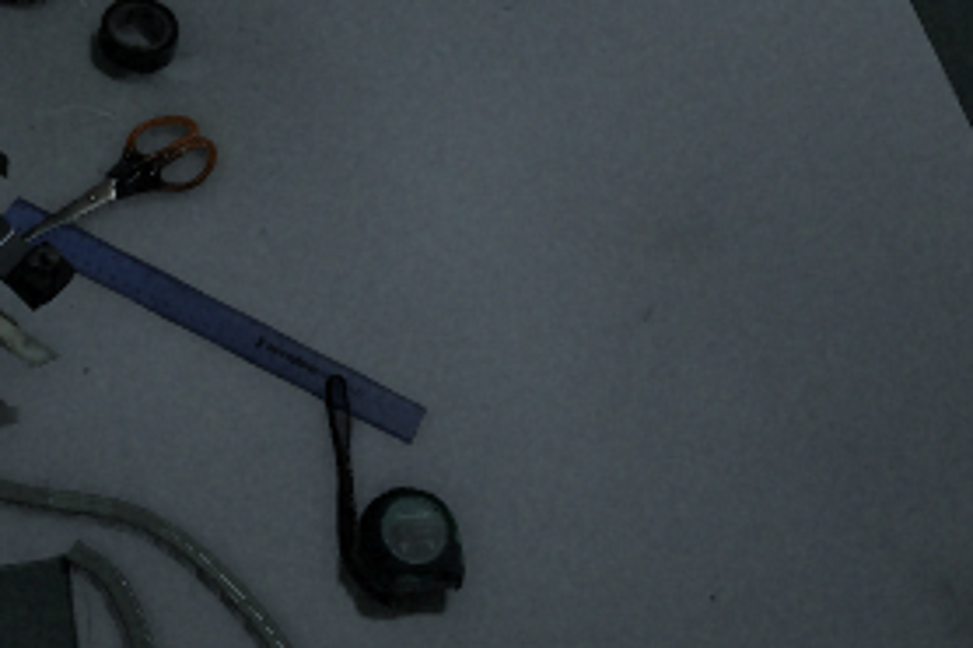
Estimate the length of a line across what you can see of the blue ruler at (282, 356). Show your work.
Actual span ≈ 28.3 cm
Endpoints: (45, 233), (418, 427)
Span in the image = √((418 − 45)² + (427 − 233)²) = 420 px
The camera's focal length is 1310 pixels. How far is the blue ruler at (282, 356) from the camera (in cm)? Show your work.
Depth = focal length × actual span ÷ span in the image = 1310 × 28.3 ÷ 420 = 88.3 cm
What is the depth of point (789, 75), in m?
1.117
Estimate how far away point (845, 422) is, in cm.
95.6
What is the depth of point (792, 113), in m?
1.096
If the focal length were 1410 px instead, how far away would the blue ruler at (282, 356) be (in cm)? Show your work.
Depth = focal length × actual span ÷ span in the image = 1410 × 28.3 ÷ 420 = 95.0 cm
